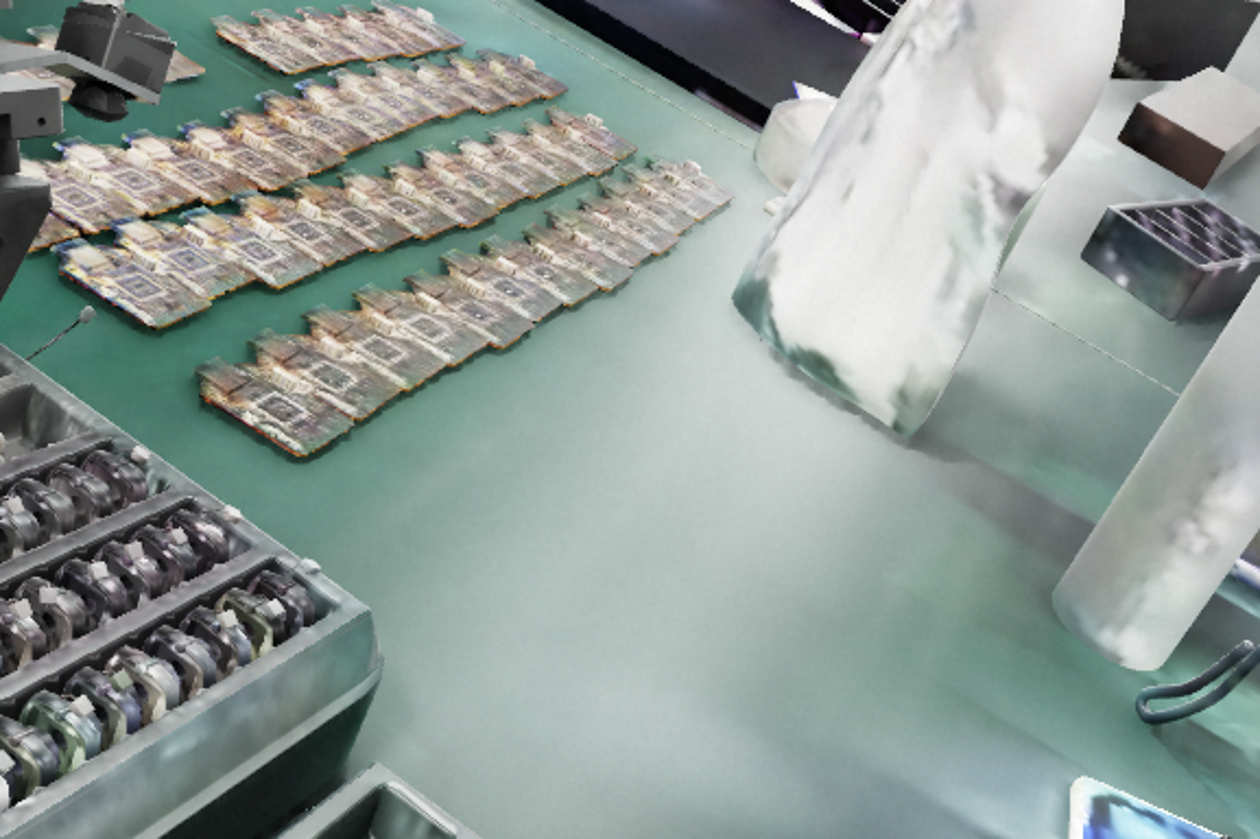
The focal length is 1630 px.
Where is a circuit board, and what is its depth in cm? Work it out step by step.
Location: (138, 282)
Edge pixels: (67, 241), (191, 316)
Apparent size = √((191 - 67)² + (316 - 241)²) = 145 px
Physical size ≈ 6.2 cm
Depth = focal length × physical size / apparent size = 1630 × 6.2 / 145 = 69.7 cm
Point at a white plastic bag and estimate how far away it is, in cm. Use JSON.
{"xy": [900, 250], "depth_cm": 85.7}
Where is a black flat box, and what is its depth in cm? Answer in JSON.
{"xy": [693, 27], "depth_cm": 133.9}
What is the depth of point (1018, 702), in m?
0.731
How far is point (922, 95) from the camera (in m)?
0.846
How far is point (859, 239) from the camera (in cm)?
86.7
